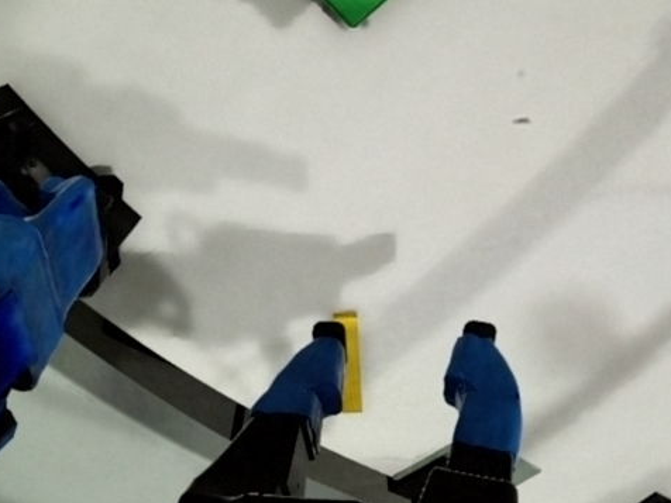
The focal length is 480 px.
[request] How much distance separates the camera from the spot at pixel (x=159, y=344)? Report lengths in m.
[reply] I'd say 0.275 metres.
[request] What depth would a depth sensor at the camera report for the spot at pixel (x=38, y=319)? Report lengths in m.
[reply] I'd estimate 0.143 metres.
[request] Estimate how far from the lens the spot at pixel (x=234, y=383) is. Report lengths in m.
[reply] About 0.290 metres.
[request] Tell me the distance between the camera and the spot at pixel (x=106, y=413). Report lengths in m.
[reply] The depth is 0.315 metres.
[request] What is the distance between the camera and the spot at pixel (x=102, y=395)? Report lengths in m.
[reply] Estimated at 0.315 metres.
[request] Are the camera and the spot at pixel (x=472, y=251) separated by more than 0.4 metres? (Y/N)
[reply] N
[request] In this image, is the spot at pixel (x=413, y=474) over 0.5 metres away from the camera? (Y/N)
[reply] N
